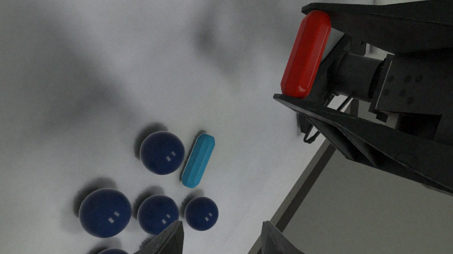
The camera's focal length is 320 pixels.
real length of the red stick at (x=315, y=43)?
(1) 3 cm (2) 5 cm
(2) 5 cm
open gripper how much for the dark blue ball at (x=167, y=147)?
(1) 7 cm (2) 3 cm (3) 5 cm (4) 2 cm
(2) 3 cm
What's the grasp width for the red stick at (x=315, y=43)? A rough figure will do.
2 cm.
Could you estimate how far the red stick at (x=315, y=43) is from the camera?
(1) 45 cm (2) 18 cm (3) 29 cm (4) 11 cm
(2) 18 cm
